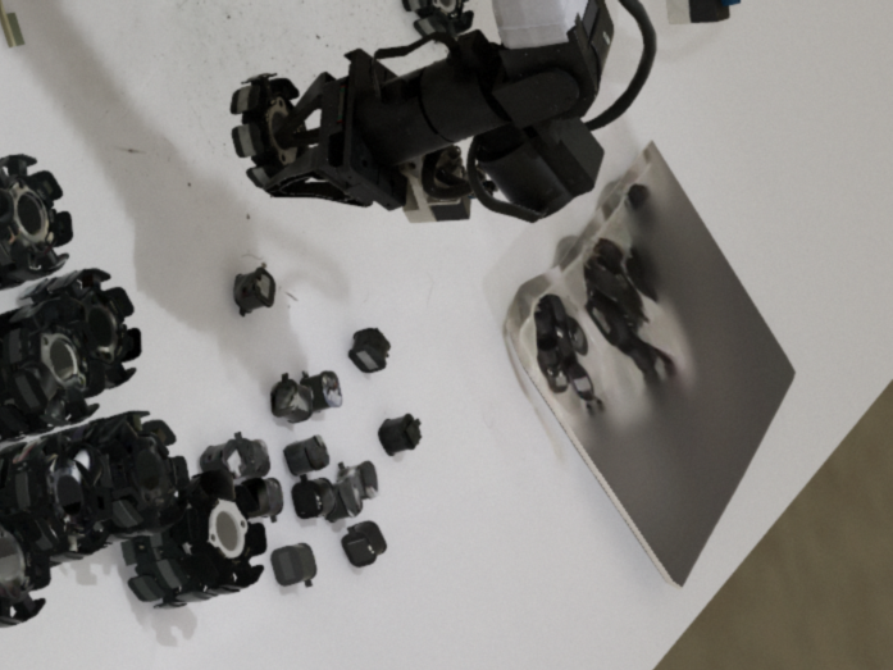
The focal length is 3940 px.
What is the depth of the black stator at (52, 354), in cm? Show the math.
Actual span ≈ 8.8 cm
Endpoints: (44, 301), (63, 426)
Span in pixels = sqrt((63 - 44)^2 + (426 - 301)^2) = 126 px
Depth = focal length * actual span / span in pixels = 3940 * 8.8 / 126 = 275.2 cm
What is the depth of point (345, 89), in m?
2.739
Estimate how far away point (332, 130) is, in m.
2.727
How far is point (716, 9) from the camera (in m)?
3.314
